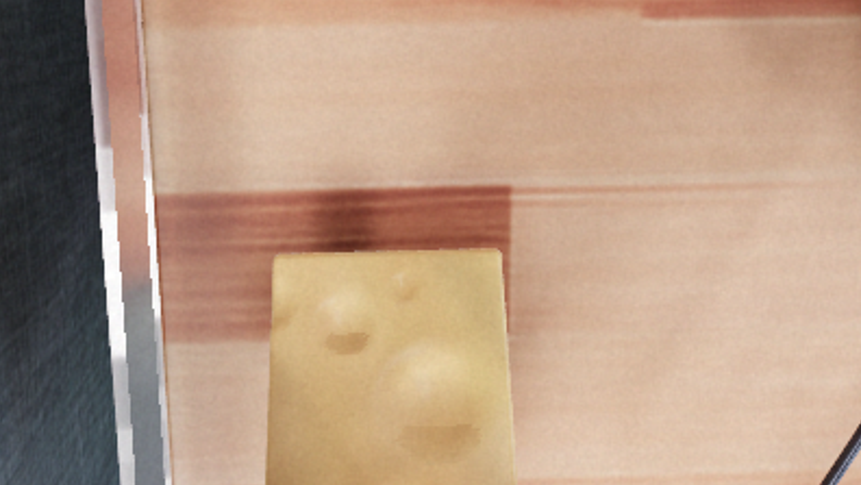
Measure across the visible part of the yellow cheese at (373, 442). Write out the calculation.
Physical size ≈ 3.8 cm
Edges: (267, 442), (515, 442)
Size in the image = 515 − 267 = 248 px
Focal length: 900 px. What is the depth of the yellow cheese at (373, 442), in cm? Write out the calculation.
Depth = focal length × physical size ÷ size in the image = 900 × 3.8 ÷ 248 = 13.8 cm
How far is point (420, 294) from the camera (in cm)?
14.6
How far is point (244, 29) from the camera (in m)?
0.165
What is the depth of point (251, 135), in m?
0.169
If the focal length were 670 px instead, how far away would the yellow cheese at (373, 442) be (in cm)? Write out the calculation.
Depth = focal length × physical size ÷ size in the image = 670 × 3.8 ÷ 248 = 10.3 cm
